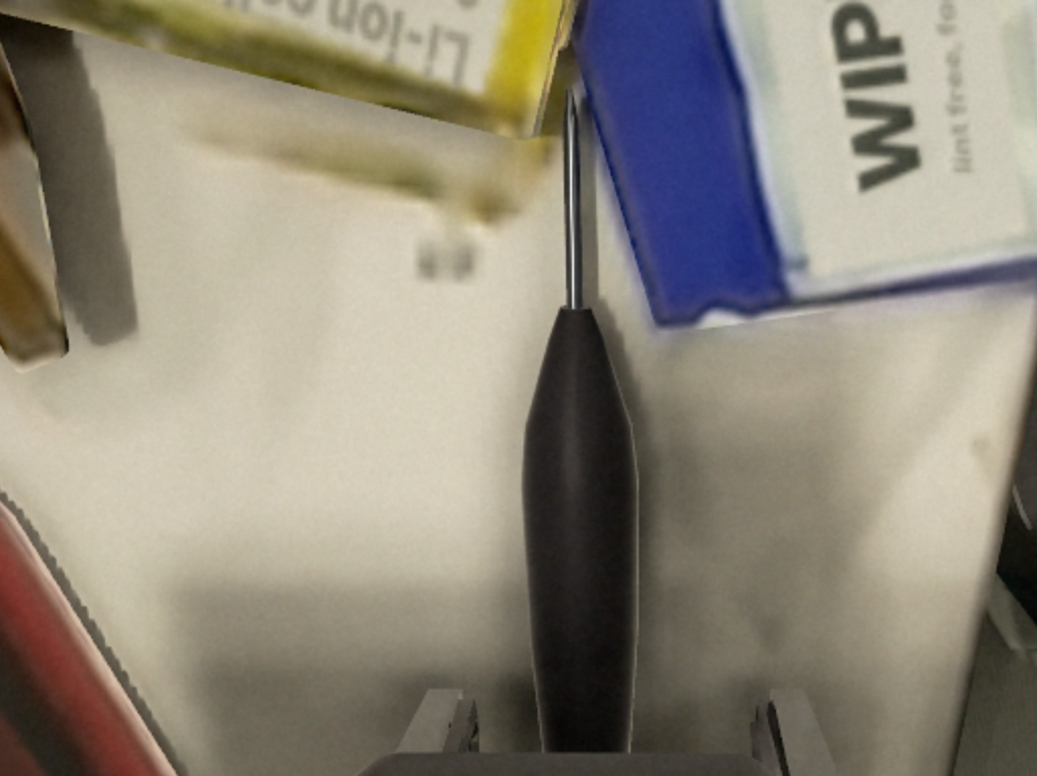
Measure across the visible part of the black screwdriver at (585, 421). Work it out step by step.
True span ≈ 1.2 cm
Endpoints: (525, 421), (630, 421)
Span in pixels = 630 - 525 = 105 px
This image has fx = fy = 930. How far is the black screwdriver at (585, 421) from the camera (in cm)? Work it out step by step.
Distance = focal length * true span / span in pixels = 930 * 1.2 / 105 = 10.6 cm
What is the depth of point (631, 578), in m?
0.115
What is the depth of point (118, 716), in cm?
13.2
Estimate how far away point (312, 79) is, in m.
0.095
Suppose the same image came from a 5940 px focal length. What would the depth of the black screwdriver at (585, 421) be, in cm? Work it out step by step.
Distance = focal length * true span / span in pixels = 5940 * 1.2 / 105 = 67.9 cm
